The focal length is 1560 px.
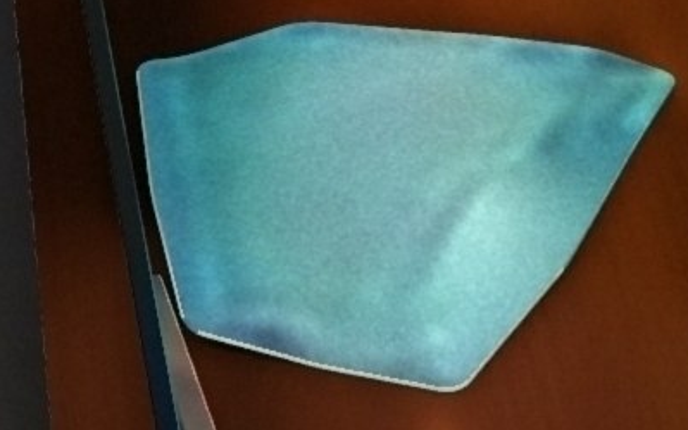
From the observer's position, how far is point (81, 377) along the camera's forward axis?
16.05 inches

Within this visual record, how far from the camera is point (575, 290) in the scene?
42.3cm

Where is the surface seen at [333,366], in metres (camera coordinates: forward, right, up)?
(0.408, -0.003, -0.040)

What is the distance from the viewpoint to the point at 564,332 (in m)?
0.42

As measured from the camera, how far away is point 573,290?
1.389 ft

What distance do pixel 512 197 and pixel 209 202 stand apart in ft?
0.28

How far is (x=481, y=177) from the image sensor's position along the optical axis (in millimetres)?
437

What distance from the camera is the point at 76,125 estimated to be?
44.8 centimetres

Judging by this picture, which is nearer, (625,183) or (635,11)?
(625,183)

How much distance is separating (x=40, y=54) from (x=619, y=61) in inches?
6.76

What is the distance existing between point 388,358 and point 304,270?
0.03 meters

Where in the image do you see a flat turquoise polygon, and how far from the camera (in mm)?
(452,194), 434 mm

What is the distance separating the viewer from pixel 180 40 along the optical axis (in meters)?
0.46

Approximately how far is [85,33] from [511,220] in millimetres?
140

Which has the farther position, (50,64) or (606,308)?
(50,64)

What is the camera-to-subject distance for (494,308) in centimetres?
41.7

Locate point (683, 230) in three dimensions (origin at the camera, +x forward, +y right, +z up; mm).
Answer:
(434, 95, -4)
